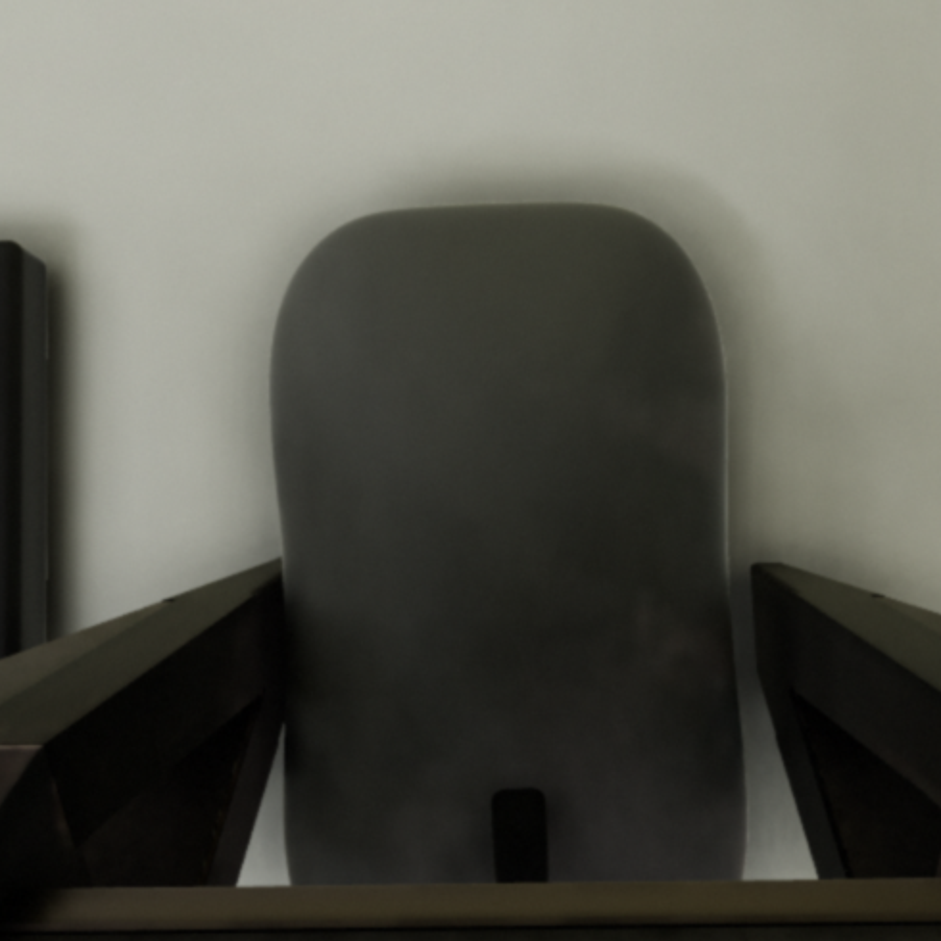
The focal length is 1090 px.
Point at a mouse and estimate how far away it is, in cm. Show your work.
Position in the image: (534, 383)
Opposite edges: (282, 552), (727, 537)
Span in pixels = sqrt((727 - 282)^2 + (552 - 537)^2) = 445 px
Real span: about 5.8 cm
Distance from the camera = focal length * real span / span in pixels = 1090 * 5.8 / 445 = 14.2 cm
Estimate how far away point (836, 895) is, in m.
0.083
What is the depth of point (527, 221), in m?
0.147
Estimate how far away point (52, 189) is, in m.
0.176
